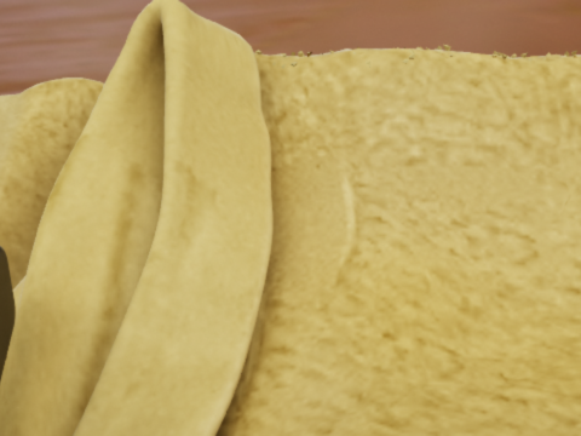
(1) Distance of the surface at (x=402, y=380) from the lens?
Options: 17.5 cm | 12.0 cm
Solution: 12.0 cm
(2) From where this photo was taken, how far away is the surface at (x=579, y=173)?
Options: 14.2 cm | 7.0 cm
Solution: 14.2 cm
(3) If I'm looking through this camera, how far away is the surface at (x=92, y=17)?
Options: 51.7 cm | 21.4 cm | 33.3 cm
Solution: 21.4 cm
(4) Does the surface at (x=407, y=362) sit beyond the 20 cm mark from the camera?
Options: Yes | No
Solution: No
